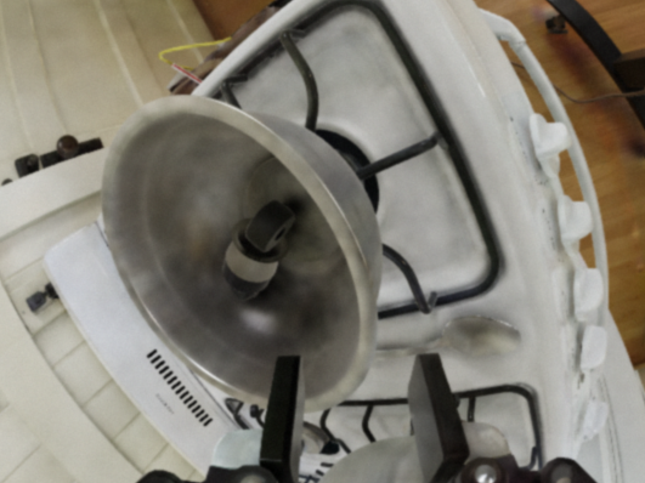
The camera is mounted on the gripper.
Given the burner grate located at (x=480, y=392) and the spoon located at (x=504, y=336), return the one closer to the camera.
the spoon

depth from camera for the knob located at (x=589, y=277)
22.3 cm

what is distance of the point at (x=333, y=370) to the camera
16.3 cm

